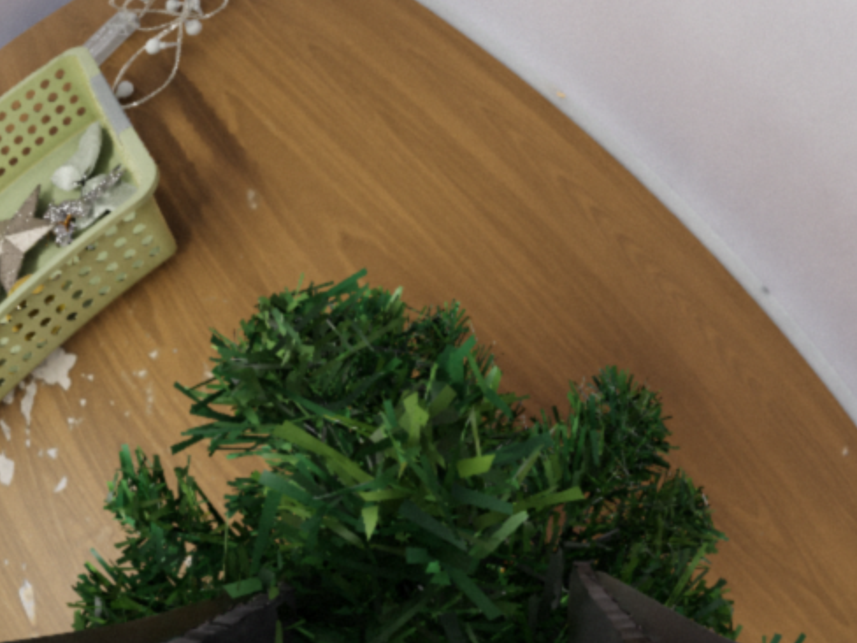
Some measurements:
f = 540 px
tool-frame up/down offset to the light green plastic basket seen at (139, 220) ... 8.2 cm up.
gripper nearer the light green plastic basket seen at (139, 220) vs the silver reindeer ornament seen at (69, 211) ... The light green plastic basket.
